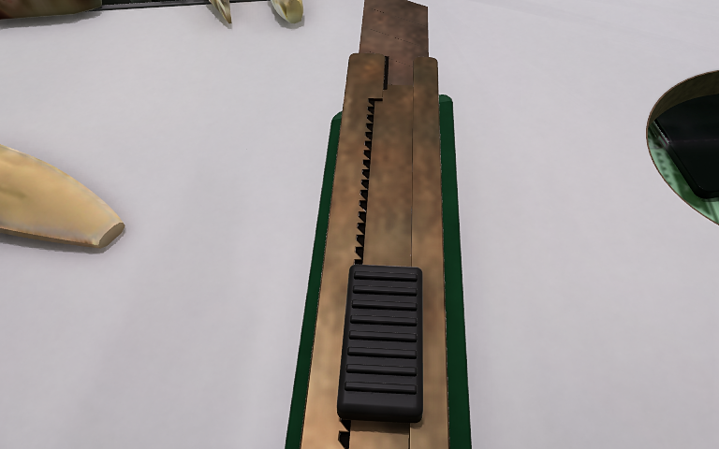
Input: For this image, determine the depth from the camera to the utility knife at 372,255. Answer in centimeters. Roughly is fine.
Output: 12 cm.
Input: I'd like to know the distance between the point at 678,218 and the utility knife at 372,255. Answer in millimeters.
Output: 109 mm.
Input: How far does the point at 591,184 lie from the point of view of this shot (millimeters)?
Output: 194 mm.
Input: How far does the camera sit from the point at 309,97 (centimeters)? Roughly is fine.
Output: 23 cm.
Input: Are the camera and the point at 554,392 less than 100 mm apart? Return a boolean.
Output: False
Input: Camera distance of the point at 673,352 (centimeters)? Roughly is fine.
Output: 16 cm.
